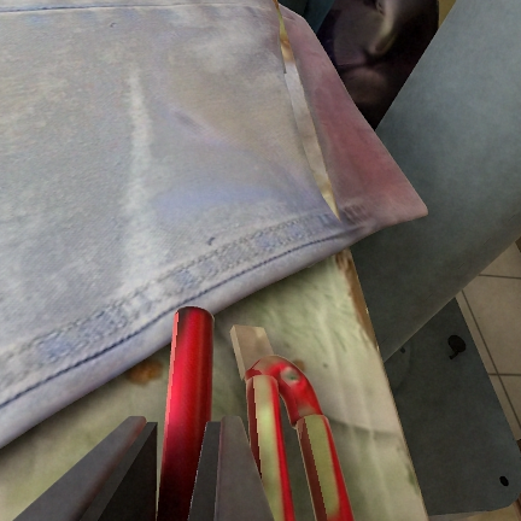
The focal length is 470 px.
[request] What lateral and vertical jog brings the TCP onto the line toward the red thread snips at column 304, row 411?
1. right by 0.029 meters; up by 0.011 meters 2. left by 0.029 meters; up by 0.011 meters
[reply] 1
[request] Along the direction of approach, how far does the red thread snips at column 304, row 411 lie ahead of the tips (m)?
[reply] 0.024 meters.
